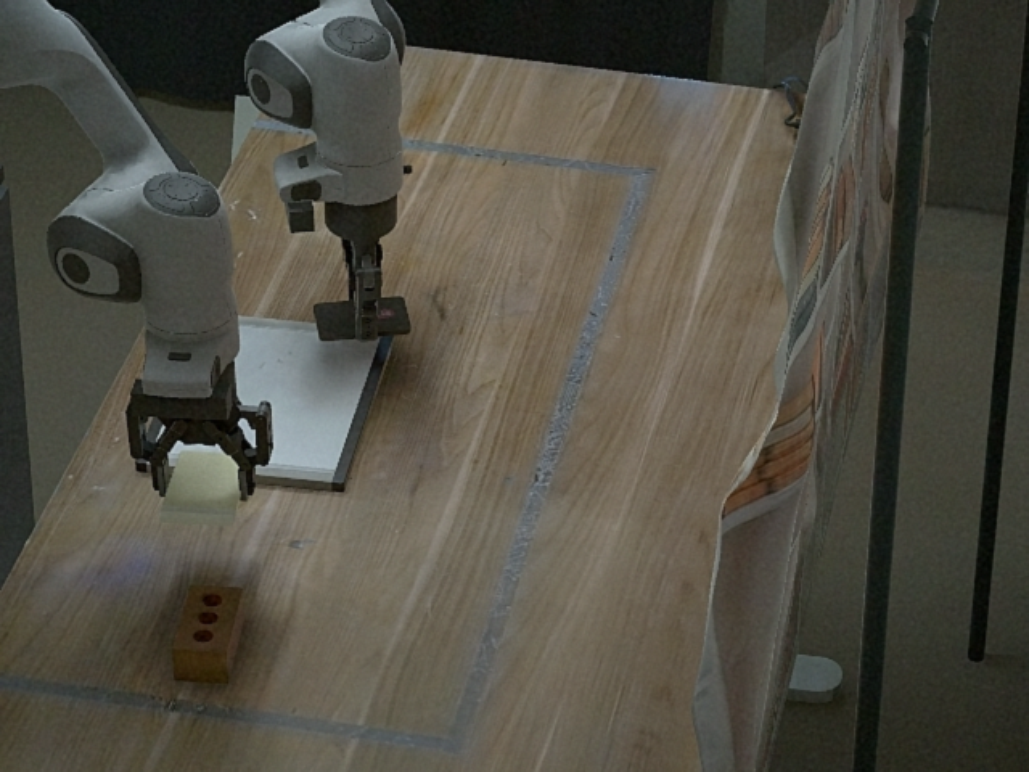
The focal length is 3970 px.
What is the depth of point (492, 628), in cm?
380.7
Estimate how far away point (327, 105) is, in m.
3.978
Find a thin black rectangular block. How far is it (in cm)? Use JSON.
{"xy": [340, 328], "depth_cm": 413.8}
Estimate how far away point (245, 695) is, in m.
3.720
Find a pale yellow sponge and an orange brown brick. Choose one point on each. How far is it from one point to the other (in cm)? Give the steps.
Pale yellow sponge: pixel (201, 491), depth ~ 380.8 cm
Orange brown brick: pixel (224, 607), depth ~ 376.9 cm
Offset in the image plane ~ 11.2 cm
Depth offset = 380.8 - 376.9 = 3.9 cm
Straight-line distance = sqrt(offset in the image plane**2 + depth offset**2) = sqrt(11.2**2 + 3.9**2) = 11.9 cm
